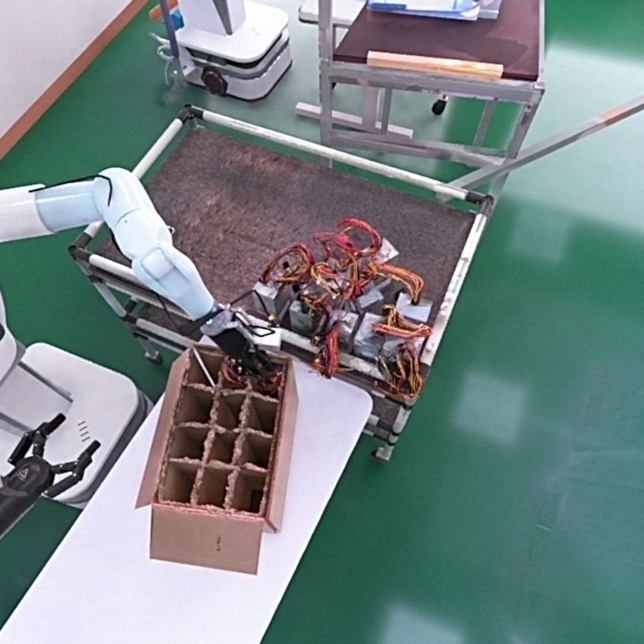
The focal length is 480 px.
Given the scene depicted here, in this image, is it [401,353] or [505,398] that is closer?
[401,353]

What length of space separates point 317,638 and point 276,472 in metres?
0.93

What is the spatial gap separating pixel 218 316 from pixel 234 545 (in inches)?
20.04

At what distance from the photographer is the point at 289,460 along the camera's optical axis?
4.390 feet

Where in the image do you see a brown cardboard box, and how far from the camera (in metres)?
(214, 471), 1.167 metres

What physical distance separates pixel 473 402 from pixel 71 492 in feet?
5.18

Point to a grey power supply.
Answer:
(378, 328)

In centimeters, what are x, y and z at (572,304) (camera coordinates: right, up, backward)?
(116.4, 7.3, -227.4)

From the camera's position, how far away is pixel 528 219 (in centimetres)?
252.8

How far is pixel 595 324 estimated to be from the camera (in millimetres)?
2221

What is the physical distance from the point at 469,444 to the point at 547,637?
699 millimetres

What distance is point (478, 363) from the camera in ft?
6.99

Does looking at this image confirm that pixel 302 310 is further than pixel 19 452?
Yes

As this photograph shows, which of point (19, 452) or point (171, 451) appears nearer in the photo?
point (19, 452)

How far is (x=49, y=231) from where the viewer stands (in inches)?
38.88

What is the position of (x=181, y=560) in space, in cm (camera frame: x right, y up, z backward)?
(-31.7, -54.1, -105.4)

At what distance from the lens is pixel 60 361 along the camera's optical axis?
185.7 cm

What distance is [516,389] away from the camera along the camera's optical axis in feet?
6.79

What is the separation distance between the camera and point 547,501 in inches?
72.31
